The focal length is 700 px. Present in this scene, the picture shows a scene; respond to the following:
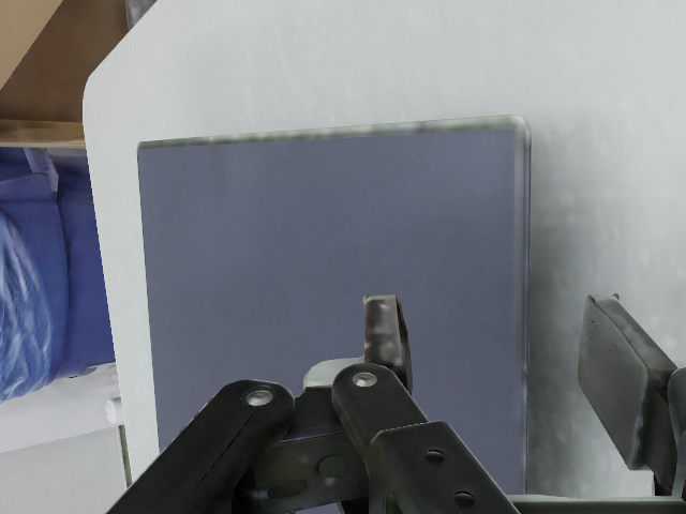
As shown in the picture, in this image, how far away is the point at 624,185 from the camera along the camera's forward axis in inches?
9.55

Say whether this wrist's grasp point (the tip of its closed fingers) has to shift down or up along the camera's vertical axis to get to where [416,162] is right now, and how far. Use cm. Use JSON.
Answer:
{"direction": "up", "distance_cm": 5.2}

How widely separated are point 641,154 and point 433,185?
7.0 centimetres

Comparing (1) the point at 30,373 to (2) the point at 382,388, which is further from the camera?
(1) the point at 30,373

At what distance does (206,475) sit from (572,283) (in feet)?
0.636

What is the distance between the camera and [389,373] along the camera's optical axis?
12.6cm

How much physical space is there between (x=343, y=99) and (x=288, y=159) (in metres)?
0.065

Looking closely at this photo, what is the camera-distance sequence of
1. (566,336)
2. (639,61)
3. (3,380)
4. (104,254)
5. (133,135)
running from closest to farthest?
(639,61) → (566,336) → (133,135) → (104,254) → (3,380)

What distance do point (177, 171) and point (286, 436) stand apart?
0.978ft

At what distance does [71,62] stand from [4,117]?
0.175 metres

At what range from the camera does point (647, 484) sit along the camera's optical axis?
0.801 feet

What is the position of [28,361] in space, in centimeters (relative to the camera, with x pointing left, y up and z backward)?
(60.2, -20.0, -134.7)

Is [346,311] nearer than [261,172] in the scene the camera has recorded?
Yes

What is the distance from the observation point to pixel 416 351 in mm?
259

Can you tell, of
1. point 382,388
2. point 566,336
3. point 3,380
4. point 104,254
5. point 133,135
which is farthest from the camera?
point 3,380

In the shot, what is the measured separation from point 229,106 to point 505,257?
0.881 ft

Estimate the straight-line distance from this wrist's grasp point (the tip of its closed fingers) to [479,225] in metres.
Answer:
0.064

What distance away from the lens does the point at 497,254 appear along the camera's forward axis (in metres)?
0.224

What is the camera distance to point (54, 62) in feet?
4.380

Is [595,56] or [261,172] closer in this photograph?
[595,56]

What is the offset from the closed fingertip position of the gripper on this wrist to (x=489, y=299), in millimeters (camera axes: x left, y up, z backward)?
(-13, 5, -57)

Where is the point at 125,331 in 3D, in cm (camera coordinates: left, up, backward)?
(18.6, -6.4, -60.3)

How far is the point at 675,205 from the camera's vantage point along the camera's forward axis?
0.229m

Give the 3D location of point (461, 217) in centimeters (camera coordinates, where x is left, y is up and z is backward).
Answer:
(-3.9, 1.3, -23.4)

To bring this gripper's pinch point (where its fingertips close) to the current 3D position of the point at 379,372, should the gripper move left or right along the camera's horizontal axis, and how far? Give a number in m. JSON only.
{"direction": "left", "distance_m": 0.028}

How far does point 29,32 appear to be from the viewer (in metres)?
0.840

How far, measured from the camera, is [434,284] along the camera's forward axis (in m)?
0.248
